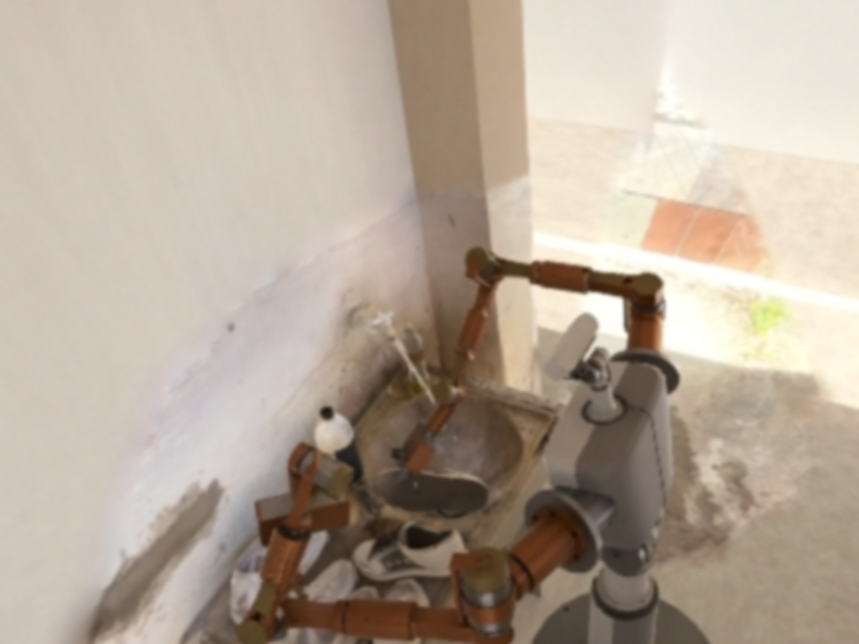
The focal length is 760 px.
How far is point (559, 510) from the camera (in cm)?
134.2
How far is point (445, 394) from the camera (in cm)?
188.7
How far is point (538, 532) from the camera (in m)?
1.322
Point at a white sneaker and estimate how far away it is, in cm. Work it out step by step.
Location: (390, 562)
Edge pixels: (407, 521), (411, 576)
Apparent size = sqrt((411 - 407)^2 + (576 - 521)^2) = 55 px
True size: about 13.2 cm
Distance from the camera = focal length * true size / apparent size = 760 * 13.2 / 55 = 182.4 cm
